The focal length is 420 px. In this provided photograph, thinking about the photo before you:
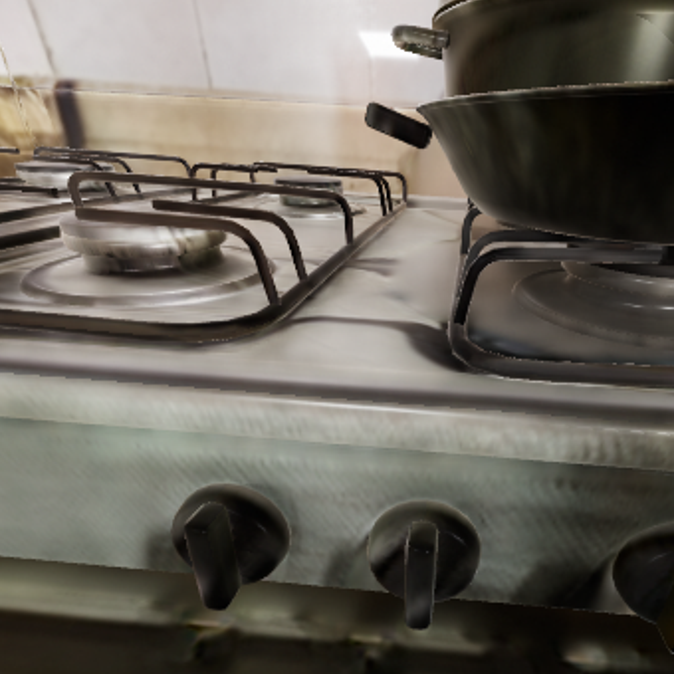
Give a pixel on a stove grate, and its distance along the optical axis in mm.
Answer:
[599, 373], 118 mm

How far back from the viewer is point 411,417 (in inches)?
4.58

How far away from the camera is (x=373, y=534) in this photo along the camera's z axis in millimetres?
126

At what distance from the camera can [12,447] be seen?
0.168 metres

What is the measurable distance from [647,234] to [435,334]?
8.4 centimetres

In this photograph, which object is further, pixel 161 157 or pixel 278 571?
pixel 161 157

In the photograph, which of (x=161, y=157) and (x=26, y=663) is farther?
(x=161, y=157)

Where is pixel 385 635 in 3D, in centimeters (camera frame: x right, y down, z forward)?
(2.2, 13.1, 16.0)

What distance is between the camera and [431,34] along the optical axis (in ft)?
1.212

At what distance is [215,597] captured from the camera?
132mm

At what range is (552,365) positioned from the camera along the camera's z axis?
4.86 inches

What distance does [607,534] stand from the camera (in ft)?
0.365

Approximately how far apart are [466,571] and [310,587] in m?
0.102

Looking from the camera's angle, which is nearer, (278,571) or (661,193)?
(661,193)

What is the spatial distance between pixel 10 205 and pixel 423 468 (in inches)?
19.68

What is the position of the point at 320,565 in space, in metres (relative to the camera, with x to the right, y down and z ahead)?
(-0.004, 0.088, 0.150)

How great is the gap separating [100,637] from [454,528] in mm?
166

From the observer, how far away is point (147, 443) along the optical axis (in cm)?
15.1
